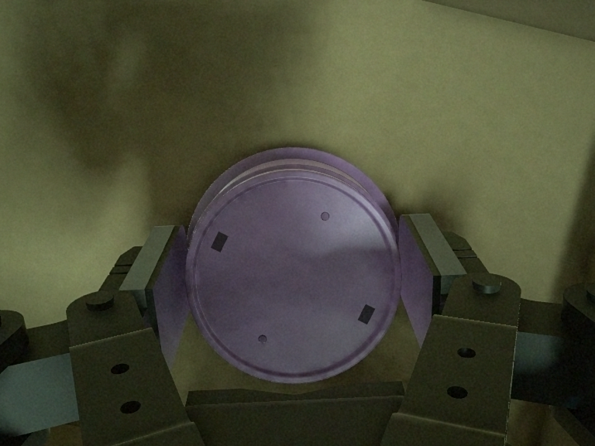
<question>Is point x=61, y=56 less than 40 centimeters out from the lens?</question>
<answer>Yes</answer>
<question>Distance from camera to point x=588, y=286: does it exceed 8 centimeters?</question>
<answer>Yes</answer>
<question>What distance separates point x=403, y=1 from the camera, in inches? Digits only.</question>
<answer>6.7</answer>
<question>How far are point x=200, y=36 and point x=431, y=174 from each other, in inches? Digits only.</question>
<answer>3.0</answer>
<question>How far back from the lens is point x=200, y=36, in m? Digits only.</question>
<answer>0.169</answer>
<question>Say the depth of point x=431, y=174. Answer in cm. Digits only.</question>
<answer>17.5</answer>
